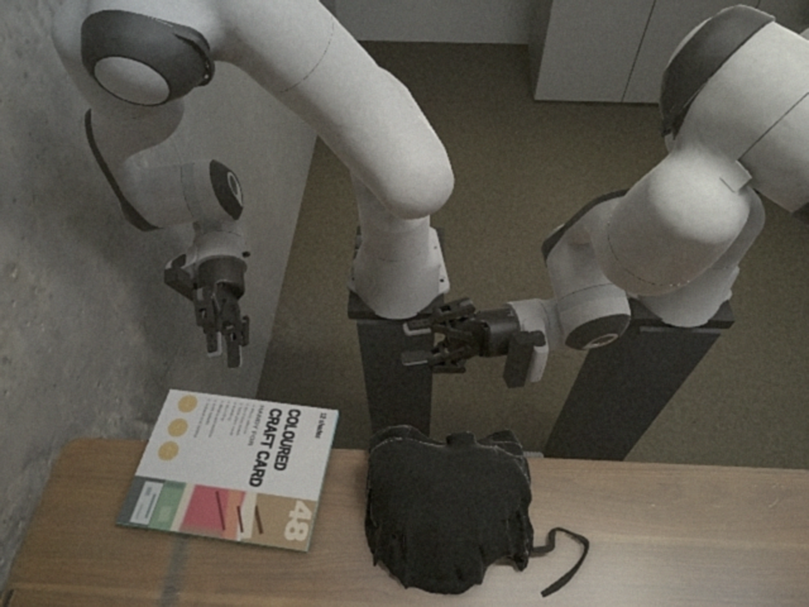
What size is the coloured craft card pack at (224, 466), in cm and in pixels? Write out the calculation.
Real span ≈ 28.2 cm
Edges: (142, 454), (323, 482)
Span in the image = √((323 − 142)² + (482 − 454)²) = 183 px
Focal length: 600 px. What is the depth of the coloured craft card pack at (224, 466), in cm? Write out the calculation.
Depth = focal length × real span ÷ span in the image = 600 × 28.2 ÷ 183 = 92.5 cm
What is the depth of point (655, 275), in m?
0.587
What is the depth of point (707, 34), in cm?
49.3
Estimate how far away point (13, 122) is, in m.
0.798
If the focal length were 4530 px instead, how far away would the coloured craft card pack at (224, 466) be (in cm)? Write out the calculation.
Depth = focal length × real span ÷ span in the image = 4530 × 28.2 ÷ 183 = 698.1 cm
